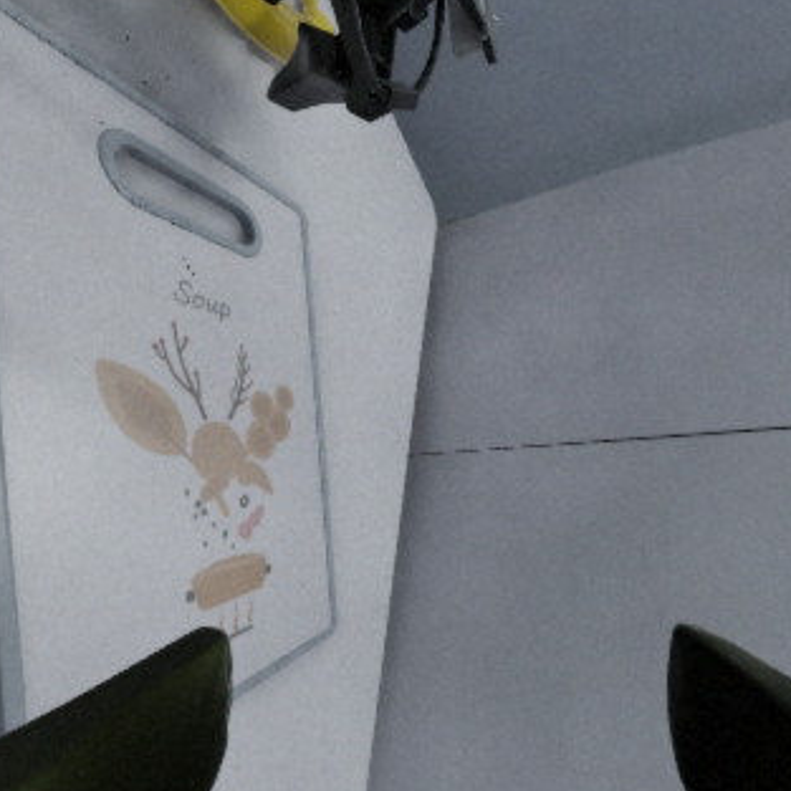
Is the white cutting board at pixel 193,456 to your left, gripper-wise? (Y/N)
Y
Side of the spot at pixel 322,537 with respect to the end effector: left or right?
left
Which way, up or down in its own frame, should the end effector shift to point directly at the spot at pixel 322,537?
down
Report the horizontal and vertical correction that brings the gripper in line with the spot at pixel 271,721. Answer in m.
0.132 metres to the left, then 0.205 metres down
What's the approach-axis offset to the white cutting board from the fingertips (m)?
about 0.187 metres
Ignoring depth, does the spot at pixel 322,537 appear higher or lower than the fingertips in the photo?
higher
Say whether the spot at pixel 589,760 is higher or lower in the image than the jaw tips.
lower
